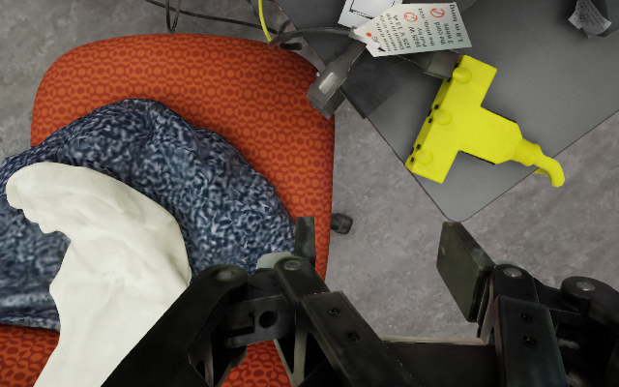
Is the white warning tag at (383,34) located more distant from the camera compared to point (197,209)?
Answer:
nope
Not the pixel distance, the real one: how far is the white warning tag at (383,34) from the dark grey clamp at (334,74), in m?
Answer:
0.051 m
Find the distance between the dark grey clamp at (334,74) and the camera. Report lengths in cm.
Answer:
36.0 cm
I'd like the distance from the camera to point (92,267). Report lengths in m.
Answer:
0.523 m
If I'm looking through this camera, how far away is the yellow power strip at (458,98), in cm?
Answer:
36.1 cm
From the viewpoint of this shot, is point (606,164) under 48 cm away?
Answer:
nope
